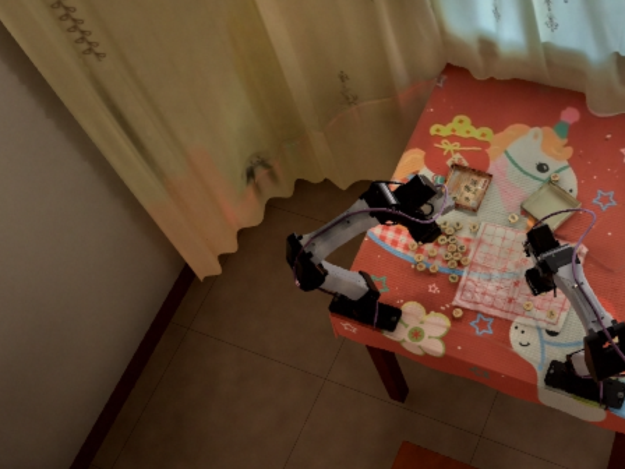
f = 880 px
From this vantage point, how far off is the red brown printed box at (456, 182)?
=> 2.55 meters
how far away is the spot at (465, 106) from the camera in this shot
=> 2.68 meters
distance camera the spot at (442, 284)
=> 2.40 meters
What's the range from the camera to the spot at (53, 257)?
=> 2.78 meters
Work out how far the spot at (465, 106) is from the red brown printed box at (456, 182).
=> 0.27 meters
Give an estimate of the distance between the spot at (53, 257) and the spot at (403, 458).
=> 1.24 meters
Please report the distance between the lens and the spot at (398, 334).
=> 2.36 meters
